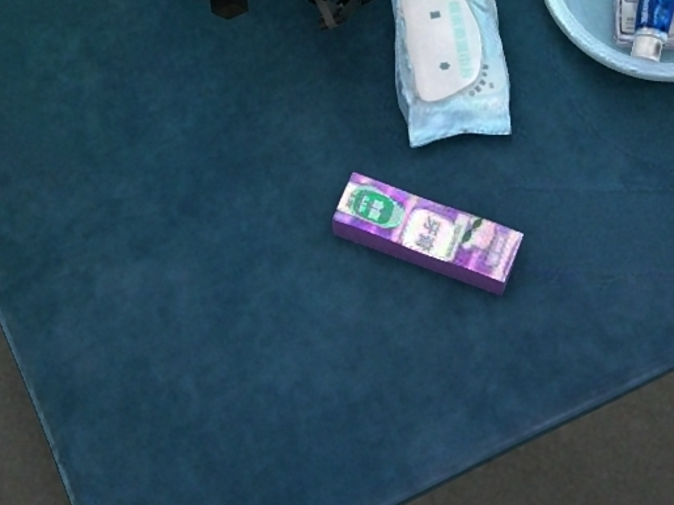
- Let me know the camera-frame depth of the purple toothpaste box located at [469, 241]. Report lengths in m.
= 1.54
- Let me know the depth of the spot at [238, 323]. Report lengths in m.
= 1.57
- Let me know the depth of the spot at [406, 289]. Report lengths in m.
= 1.57
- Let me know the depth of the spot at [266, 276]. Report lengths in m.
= 1.59
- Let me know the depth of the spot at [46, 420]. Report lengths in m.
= 1.56
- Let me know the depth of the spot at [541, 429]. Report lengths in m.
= 1.53
